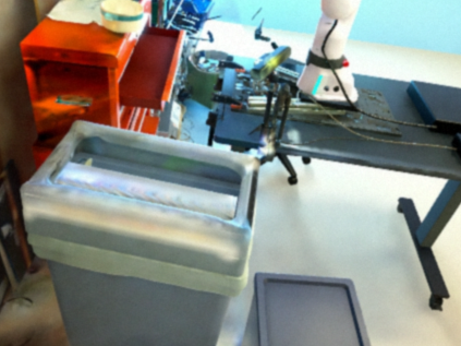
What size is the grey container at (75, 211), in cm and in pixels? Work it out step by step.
True size ~ 49.1 cm
Edge pixels: (35, 173), (252, 218)
Size in the image = sqrt((252 - 35)**2 + (218 - 173)**2) = 222 px
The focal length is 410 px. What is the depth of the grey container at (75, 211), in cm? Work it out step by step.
Distance = focal length * true size / size in the image = 410 * 49.1 / 222 = 90.7 cm
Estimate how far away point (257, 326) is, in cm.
110.5
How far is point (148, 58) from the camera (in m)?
1.48
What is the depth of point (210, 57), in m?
2.88
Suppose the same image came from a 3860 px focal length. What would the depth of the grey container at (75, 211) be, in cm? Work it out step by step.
Distance = focal length * true size / size in the image = 3860 * 49.1 / 222 = 853.7 cm
